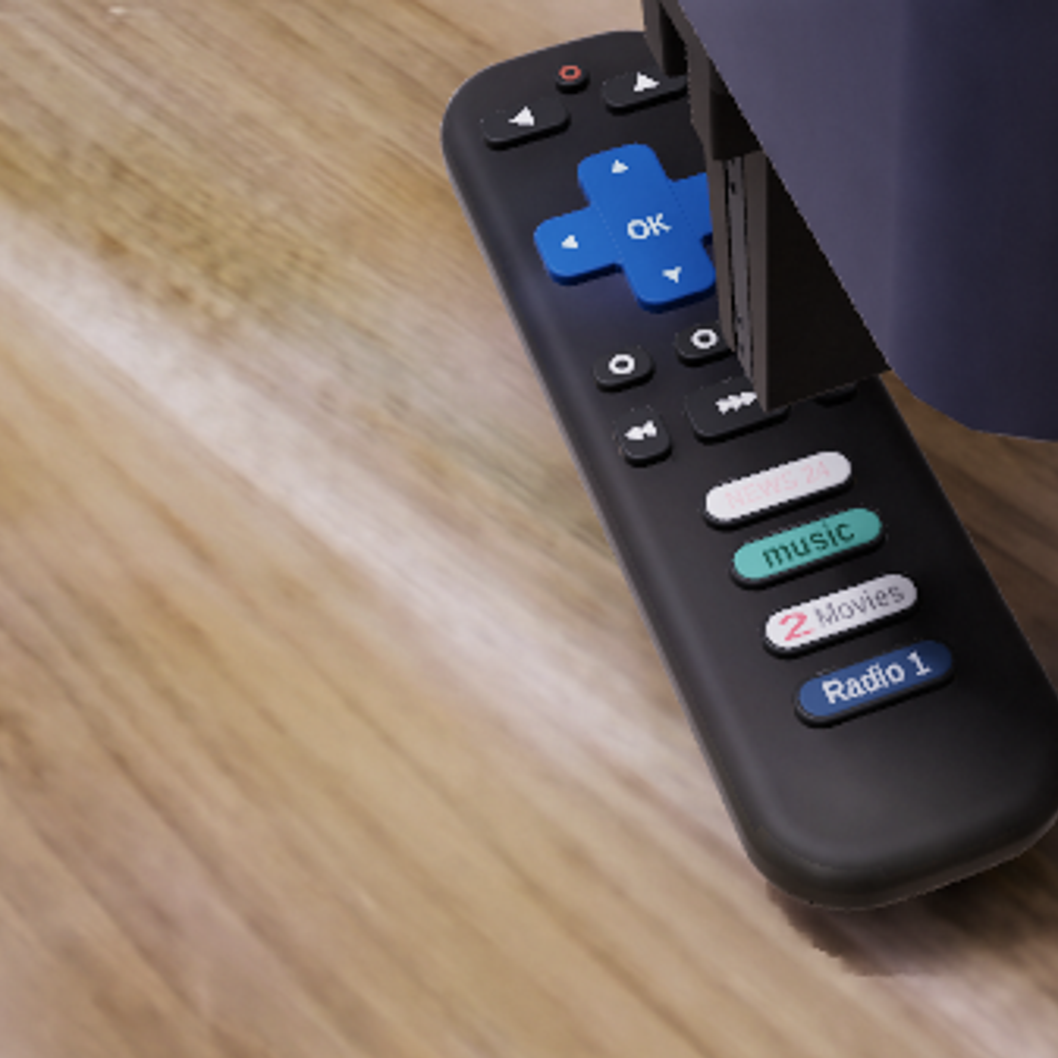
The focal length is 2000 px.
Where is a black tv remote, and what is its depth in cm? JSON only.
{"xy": [833, 755], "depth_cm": 22.3}
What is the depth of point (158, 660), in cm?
25.7
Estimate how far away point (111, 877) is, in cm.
24.1
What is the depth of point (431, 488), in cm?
27.0
